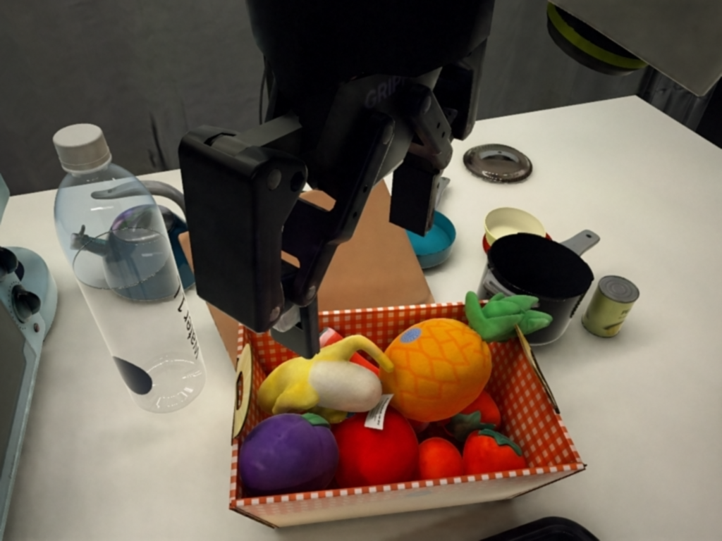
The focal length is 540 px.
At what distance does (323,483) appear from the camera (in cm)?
42.4

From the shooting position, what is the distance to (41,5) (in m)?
1.004

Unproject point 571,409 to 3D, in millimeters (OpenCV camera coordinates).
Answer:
(218, 145, 564)

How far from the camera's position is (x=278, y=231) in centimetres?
15.0

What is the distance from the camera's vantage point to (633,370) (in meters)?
0.603

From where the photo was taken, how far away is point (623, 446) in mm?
535

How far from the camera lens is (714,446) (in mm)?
537

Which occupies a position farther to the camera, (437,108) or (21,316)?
(21,316)

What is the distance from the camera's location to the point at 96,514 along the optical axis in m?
0.474

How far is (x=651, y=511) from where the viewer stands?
489 millimetres

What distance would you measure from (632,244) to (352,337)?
1.643 ft

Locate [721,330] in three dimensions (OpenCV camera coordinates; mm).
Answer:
(431, 71, 649)

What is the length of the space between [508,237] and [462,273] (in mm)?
94

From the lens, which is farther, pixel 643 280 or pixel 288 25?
pixel 643 280

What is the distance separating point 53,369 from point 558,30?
24.65 inches

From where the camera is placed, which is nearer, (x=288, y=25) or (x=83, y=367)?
(x=288, y=25)

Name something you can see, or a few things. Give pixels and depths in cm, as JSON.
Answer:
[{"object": "clear water bottle", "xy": [127, 274], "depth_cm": 41.4}, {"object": "pineapple plush", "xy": [424, 374], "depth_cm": 45.3}, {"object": "small food can", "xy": [613, 299], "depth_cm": 59.4}, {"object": "glass pot lid", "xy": [484, 162], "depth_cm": 88.4}, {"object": "banana", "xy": [301, 389], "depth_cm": 45.2}, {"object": "purple plush eggplant", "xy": [271, 446], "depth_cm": 40.1}]

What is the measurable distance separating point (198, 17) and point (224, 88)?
0.161 meters
